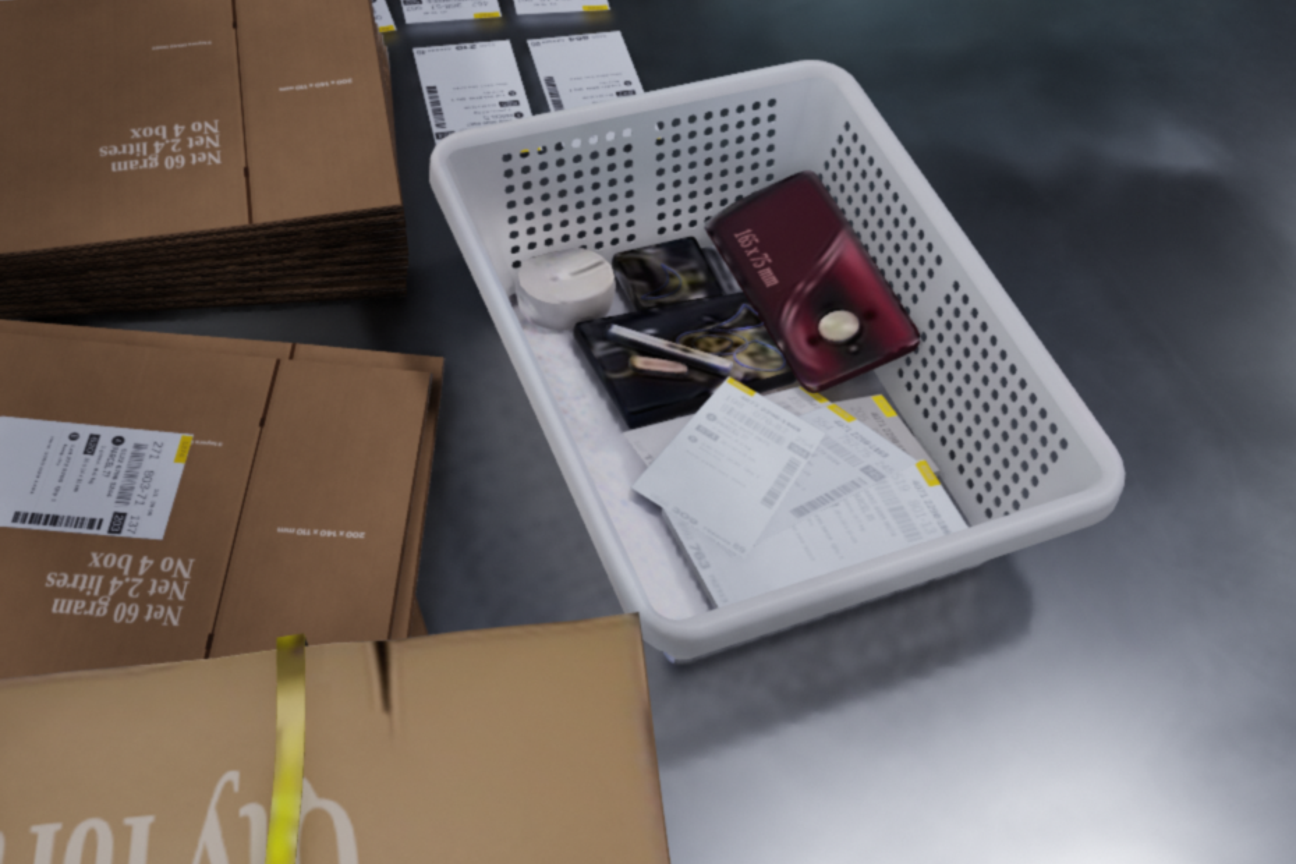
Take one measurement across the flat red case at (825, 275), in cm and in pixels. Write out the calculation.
Physical size: about 8.6 cm
Edge pixels: (758, 317), (866, 250)
Size in the image = sqrt((866 - 758)^2 + (317 - 250)^2) = 127 px
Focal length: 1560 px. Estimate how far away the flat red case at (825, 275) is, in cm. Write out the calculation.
Depth = focal length * physical size / size in the image = 1560 * 8.6 / 127 = 105.6 cm
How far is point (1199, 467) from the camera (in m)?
1.050
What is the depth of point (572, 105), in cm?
120.6
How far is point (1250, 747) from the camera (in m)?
0.920
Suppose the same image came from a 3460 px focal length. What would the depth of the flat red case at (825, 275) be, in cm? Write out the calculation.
Depth = focal length * physical size / size in the image = 3460 * 8.6 / 127 = 234.3 cm
